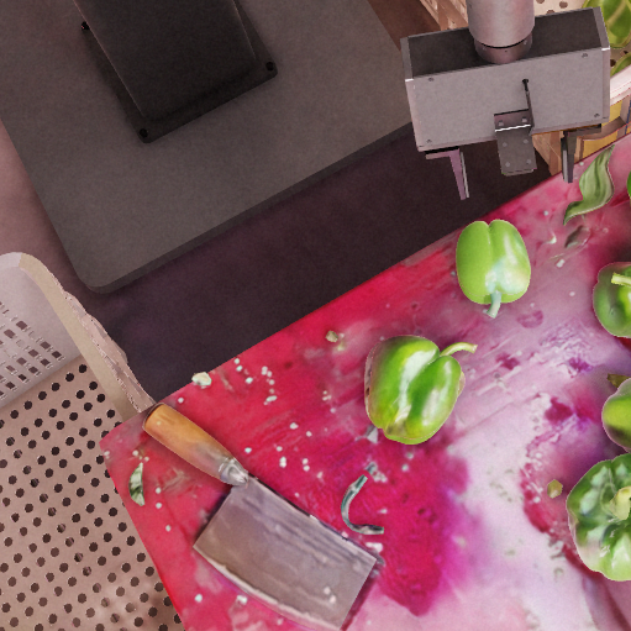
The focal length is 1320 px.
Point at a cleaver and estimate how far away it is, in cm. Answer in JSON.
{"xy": [308, 594], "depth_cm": 114.3}
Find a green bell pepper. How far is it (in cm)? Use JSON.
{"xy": [492, 246], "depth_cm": 116.5}
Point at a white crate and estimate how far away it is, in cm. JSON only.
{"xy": [114, 378], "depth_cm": 130.0}
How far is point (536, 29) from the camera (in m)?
0.976
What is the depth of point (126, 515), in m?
1.543
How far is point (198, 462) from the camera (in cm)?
116.7
